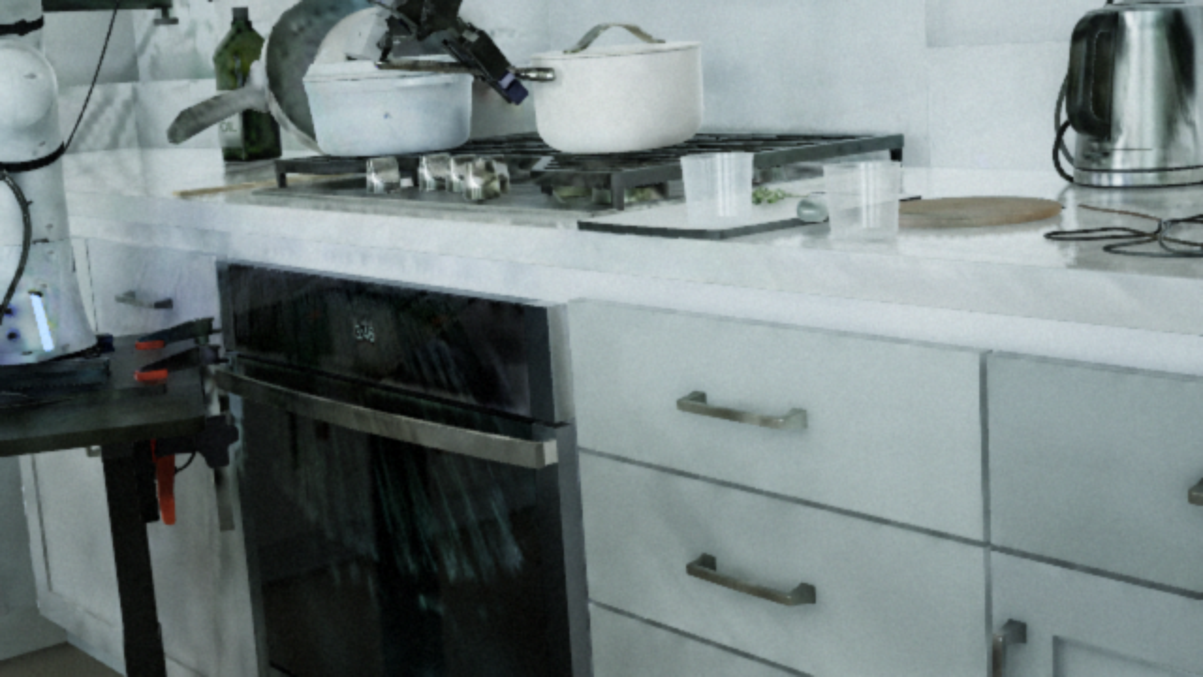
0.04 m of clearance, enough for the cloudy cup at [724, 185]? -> No.
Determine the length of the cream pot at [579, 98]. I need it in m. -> 0.2 m.
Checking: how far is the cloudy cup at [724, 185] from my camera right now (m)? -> 1.5 m.
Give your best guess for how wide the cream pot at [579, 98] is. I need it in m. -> 0.1 m.
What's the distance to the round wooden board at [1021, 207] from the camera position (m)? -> 1.6 m.
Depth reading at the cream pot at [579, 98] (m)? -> 1.9 m.
